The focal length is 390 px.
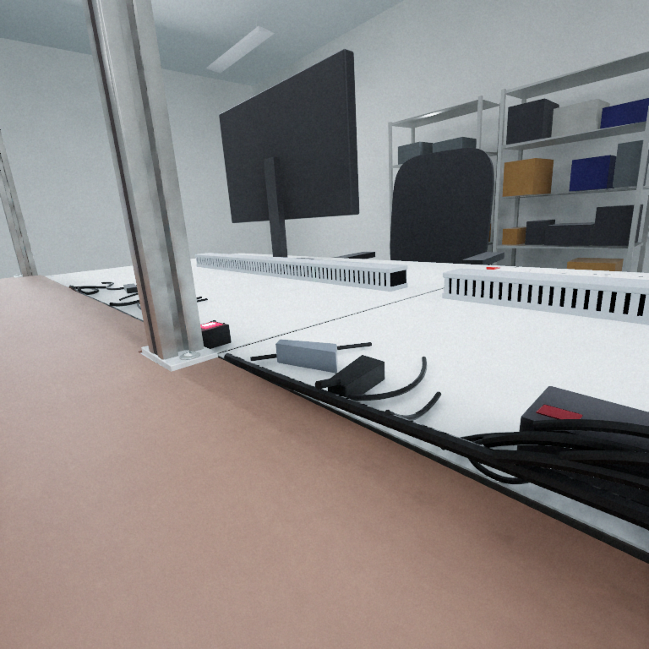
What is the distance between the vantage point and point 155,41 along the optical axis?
30.2cm

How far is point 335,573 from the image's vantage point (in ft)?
0.436

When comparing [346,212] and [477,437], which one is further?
[346,212]

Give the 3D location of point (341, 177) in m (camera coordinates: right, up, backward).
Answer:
(0.041, 0.351, -0.923)

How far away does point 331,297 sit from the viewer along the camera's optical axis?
0.650 metres

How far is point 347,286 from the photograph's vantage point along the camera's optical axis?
73.8cm

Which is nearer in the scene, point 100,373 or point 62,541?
point 62,541

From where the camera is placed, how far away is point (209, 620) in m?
0.120

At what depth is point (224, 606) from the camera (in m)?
0.124

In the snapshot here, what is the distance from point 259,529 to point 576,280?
45.9cm

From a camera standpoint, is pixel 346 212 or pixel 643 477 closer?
pixel 643 477

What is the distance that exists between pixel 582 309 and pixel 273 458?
421mm

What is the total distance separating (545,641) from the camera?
108 mm

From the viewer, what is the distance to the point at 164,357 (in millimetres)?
346

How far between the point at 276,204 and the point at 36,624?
1080 millimetres

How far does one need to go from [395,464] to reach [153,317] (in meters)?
0.250

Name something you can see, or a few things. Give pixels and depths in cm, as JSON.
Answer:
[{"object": "grey block", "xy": [321, 353], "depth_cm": 33.3}]

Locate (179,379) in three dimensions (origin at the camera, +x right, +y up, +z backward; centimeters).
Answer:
(-11.7, -4.4, -31.2)
